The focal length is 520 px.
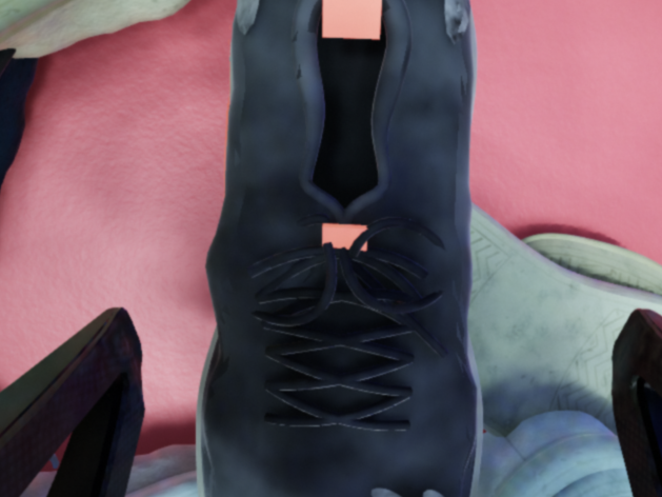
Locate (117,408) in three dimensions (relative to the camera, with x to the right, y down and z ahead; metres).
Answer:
(-0.040, 0.030, 0.099)

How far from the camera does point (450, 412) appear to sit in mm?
176

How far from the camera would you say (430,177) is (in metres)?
0.158

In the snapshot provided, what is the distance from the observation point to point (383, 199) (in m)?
0.153

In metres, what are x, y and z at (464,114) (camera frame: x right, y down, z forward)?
(0.043, -0.043, 0.166)

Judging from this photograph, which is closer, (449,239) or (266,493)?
(449,239)

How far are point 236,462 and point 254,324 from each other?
2.12 inches

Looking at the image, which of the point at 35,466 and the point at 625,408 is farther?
the point at 625,408

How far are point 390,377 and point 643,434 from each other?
8.6 cm

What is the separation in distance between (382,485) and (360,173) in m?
0.108

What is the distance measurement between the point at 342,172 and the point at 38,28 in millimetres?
117

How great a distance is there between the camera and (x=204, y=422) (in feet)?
0.627

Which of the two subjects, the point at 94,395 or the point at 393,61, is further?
the point at 393,61

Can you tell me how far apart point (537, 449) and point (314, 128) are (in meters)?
0.155

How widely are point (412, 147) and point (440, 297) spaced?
0.047 m

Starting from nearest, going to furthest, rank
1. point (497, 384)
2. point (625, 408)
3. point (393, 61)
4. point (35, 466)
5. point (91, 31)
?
1. point (35, 466)
2. point (625, 408)
3. point (393, 61)
4. point (91, 31)
5. point (497, 384)

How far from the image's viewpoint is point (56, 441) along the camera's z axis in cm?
7.7

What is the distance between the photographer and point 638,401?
94 mm

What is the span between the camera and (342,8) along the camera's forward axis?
15.0cm

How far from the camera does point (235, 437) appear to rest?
7.15 inches

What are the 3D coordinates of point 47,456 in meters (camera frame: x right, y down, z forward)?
(-0.040, 0.029, 0.075)

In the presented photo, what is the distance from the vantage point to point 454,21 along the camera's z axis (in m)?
0.161

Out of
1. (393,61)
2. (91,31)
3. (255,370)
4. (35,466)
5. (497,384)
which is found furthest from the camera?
(497,384)
